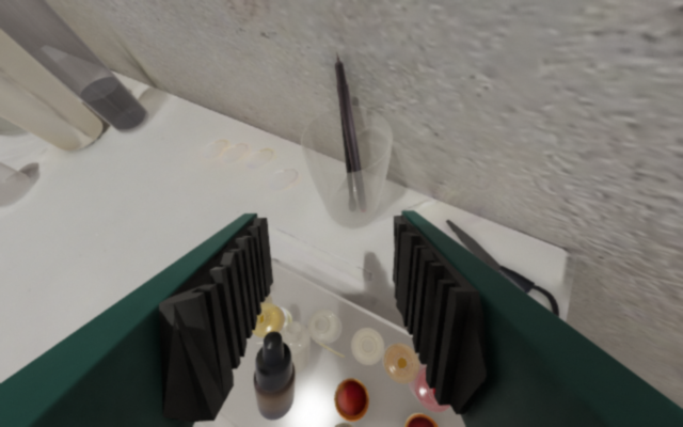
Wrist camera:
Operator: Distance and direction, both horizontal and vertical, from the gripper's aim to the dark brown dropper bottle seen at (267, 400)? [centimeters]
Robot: 4.4 to the left, 13.1 down
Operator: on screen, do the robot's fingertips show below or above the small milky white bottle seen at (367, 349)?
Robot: above
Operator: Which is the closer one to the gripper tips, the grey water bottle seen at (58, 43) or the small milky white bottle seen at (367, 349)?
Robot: small milky white bottle
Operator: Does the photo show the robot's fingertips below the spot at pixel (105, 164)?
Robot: yes
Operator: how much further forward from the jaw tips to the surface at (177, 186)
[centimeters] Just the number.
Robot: 25.1
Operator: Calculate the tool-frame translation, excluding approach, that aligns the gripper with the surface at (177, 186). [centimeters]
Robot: 20.5 to the left, 2.4 down
